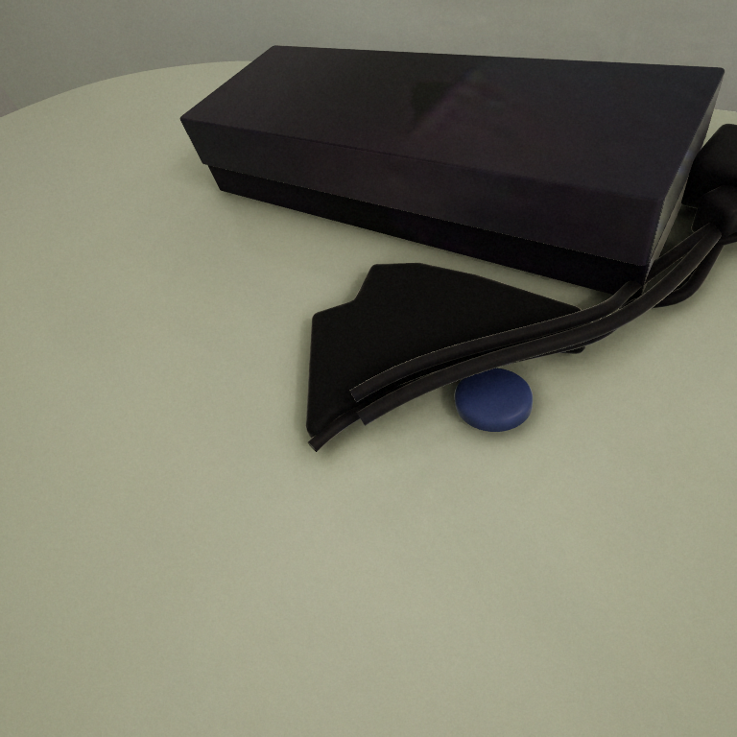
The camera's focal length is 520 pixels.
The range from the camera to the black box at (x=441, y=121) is 10.6 in.
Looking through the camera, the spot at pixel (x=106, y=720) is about 7.2 in away.
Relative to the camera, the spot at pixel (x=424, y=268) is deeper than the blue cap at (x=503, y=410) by 2.2 in.
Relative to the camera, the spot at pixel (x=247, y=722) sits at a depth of 6.8 in.
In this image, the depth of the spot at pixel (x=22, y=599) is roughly 8.6 in.
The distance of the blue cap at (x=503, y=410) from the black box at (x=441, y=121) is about 6.1 in.
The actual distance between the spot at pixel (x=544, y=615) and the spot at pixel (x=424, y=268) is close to 6.6 in.
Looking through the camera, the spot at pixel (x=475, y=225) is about 10.3 in away.
